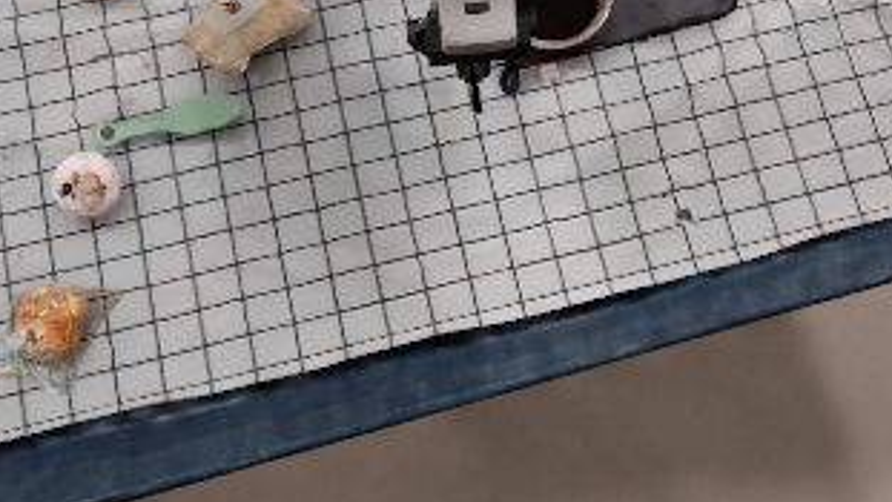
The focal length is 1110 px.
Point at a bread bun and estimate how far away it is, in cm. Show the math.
Location: (76, 314)
Edge pixels: (8, 307), (88, 347)
Span in the image = √((88 - 8)² + (347 - 307)²) = 89 px
True span ≈ 8.8 cm
Depth = focal length · true span / span in the image = 1110 · 8.8 / 89 = 109.8 cm
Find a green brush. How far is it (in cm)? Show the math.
Location: (199, 116)
Edge pixels: (92, 135), (239, 106)
Span in the image = √((239 - 92)² + (135 - 106)²) = 150 px
True span ≈ 16.7 cm
Depth = focal length · true span / span in the image = 1110 · 16.7 / 150 = 123.6 cm
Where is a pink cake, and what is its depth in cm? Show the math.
Location: (76, 176)
Edge pixels: (52, 183), (120, 183)
Span in the image = 120 - 52 = 68 px
True span ≈ 6.8 cm
Depth = focal length · true span / span in the image = 1110 · 6.8 / 68 = 111.0 cm
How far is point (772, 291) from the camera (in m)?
1.180
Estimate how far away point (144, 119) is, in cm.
121.3
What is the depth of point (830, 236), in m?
1.197
